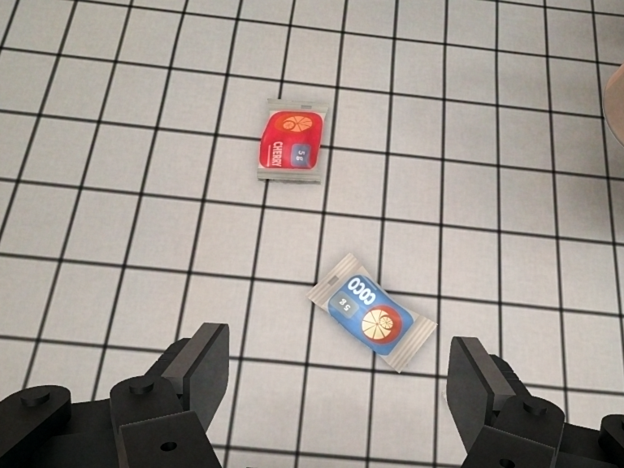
Which lies at a shorter distance from the camera: the spot at pixel [309, 407] or the red candy packet seen at [297, 136]?
Answer: the spot at pixel [309, 407]
Which lies at a shorter distance from the camera: the spot at pixel [521, 73] or the blue candy packet seen at [339, 292]?
Answer: the blue candy packet seen at [339, 292]
Which lies at a shorter distance from the camera: the spot at pixel [156, 105] or the spot at pixel [396, 441]?
Answer: the spot at pixel [396, 441]
Work out how far the spot at pixel [411, 255] is from the camera's viewpoint. Roughly is fine.
Answer: 31 cm
What is the direct line distance between the spot at pixel [411, 255] and the red candy packet seen at [297, 136]? Roughly is fine.
Answer: 11 cm
20 cm — is the spot at pixel [270, 292] closer than that to the camera? Return a boolean.
Answer: false
